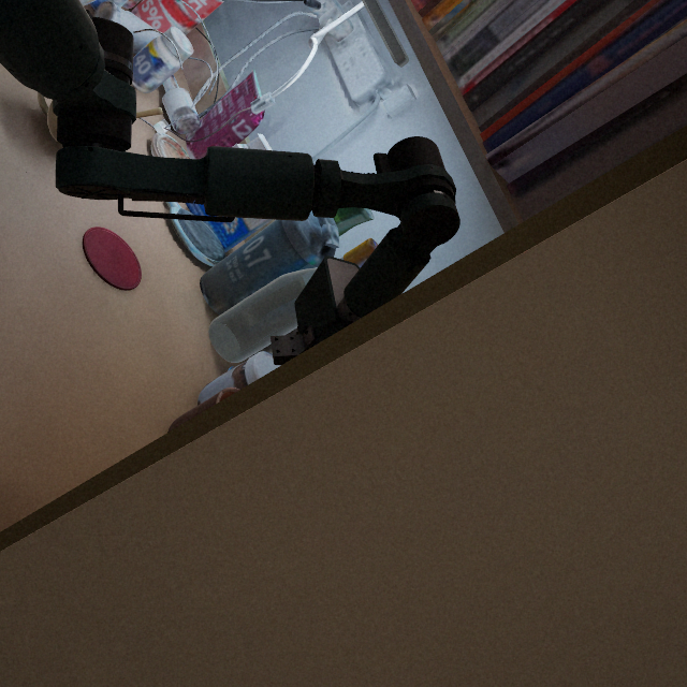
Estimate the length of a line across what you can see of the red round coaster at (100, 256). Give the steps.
Real span: about 9.4 cm
Edge pixels: (84, 232), (138, 285)
Span in pixels = sqrt((138 - 84)^2 + (285 - 232)^2) = 76 px
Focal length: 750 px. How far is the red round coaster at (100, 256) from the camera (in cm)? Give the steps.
Distance = focal length * real span / span in pixels = 750 * 9.4 / 76 = 92.8 cm
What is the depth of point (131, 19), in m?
1.238
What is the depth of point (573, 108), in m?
0.783
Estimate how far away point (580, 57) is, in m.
0.821
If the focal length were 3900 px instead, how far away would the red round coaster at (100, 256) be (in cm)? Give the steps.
Distance = focal length * real span / span in pixels = 3900 * 9.4 / 76 = 482.4 cm
